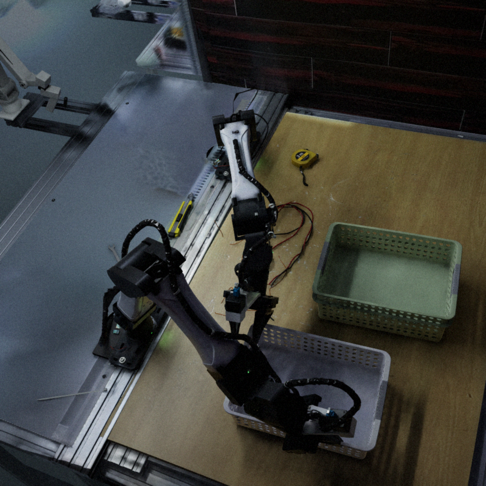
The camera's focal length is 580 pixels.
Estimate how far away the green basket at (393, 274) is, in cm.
121.3
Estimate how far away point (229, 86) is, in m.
1.906
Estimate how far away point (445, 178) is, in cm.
154.7
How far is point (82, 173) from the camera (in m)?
1.723
